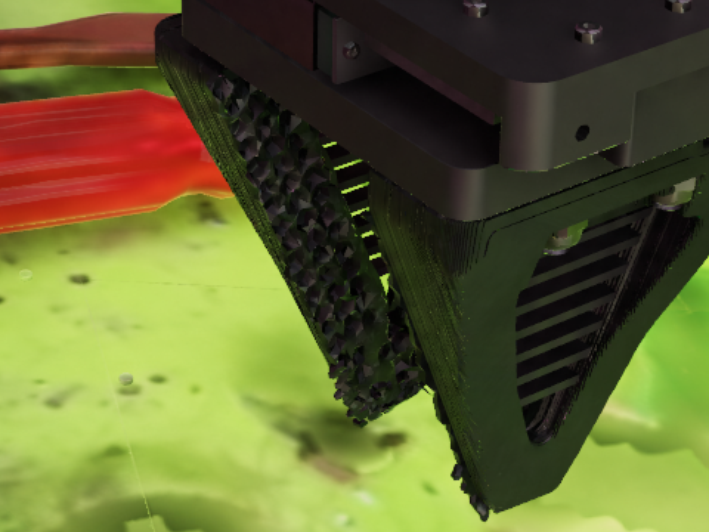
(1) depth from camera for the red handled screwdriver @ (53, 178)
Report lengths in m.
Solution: 0.582
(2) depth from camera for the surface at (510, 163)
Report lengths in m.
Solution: 0.309
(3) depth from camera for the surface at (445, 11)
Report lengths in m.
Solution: 0.319
